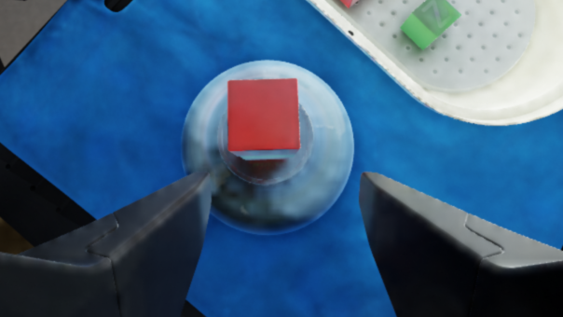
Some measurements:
Q: In the wrist view, how should the gripper be shifted to sit in line with the green cube near <432, 25>? A rough figure will do.
A: 13 cm right and 4 cm up.
Q: Measured only along the gripper's pointing direction, how far away from the fingertips is the green cube near <432, 25>? A rough figure will do.
A: 20 cm forward.
Q: Looking at the wrist feed, should the fingers be moved up or down to point at the surface at <547, 218>?
A: Down, in the camera frame.
Q: Before grasping the surface at <547, 218>, does the gripper need to go left? Answer yes or no.
A: No.
Q: Is the surface at <535, 79> leftwards compared to the claw? Answer yes or no.
A: No.
Q: How much up or down, in gripper terms, separates the jaws' aim from the surface at <366, 313>? A rough figure will do.
A: Target offset 18 cm down.
